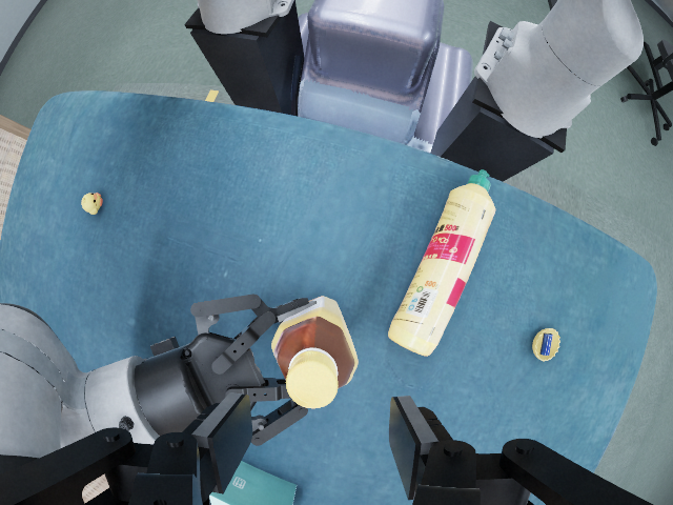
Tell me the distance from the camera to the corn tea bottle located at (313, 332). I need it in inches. Maybe 7.5 inches.
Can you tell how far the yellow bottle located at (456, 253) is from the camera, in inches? Roughly 12.0 inches.
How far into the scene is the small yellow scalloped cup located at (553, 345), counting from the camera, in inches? The depth is 13.4 inches.
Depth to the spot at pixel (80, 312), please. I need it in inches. That's 14.1 inches.
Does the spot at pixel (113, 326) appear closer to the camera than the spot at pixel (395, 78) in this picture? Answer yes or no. yes
